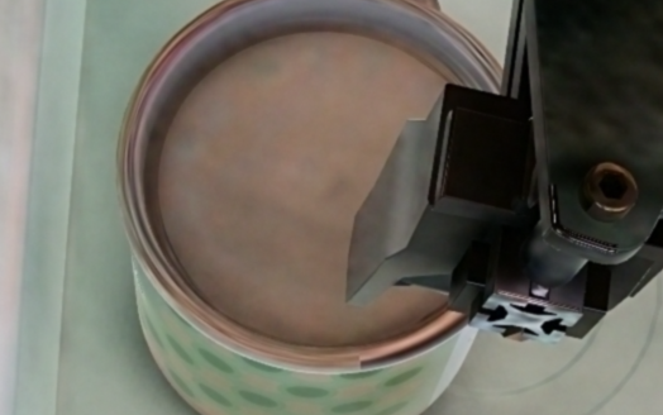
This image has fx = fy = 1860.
(1) From pixel <424, 161>, how far is pixel <653, 352>? Give it in m.
Solution: It comes to 0.156 m.
(2) What's the camera depth reading for pixel <118, 392>? Give it in m.
Solution: It's roughly 0.334 m from the lens.
(3) Give an estimate of the distance between pixel <61, 227> and pixel <395, 260>. Give it in m.
Solution: Somewhere around 0.140 m.
(4) How far off is pixel <267, 290> from pixel <28, 219>? Give it in m.
Solution: 0.039 m or so.
(5) For this image, is the camera closer to pixel <395, 260> or not, when compared with pixel <267, 290>?
Solution: Yes
(6) distance from camera to pixel <424, 161>? Give it in m.
Solution: 0.199 m, roughly.
(7) distance from camera to pixel <61, 227>? Give it in m.
Solution: Depth: 0.332 m.
(8) From where this photo was taken, how far away is pixel <28, 219>? Give it in m.
Solution: The camera is 0.288 m from pixel <28, 219>.
